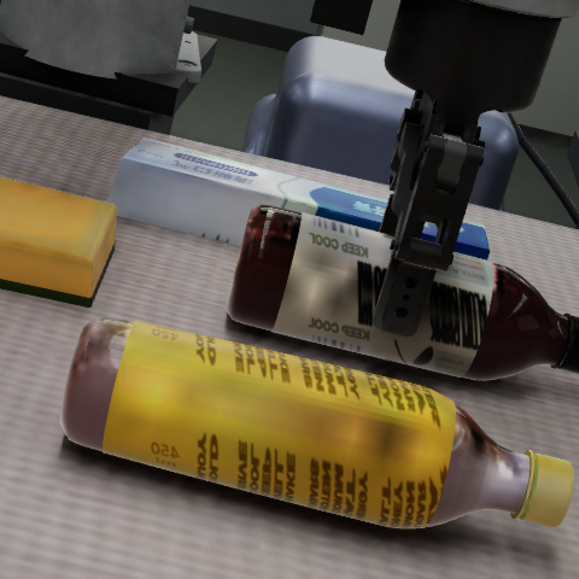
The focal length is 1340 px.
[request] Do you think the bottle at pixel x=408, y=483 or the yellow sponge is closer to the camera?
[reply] The bottle
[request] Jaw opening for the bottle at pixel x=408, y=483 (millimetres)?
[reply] 58 millimeters
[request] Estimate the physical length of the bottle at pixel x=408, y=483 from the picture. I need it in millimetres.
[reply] 188 millimeters
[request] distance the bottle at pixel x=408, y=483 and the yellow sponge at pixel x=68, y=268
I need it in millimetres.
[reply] 228 millimeters
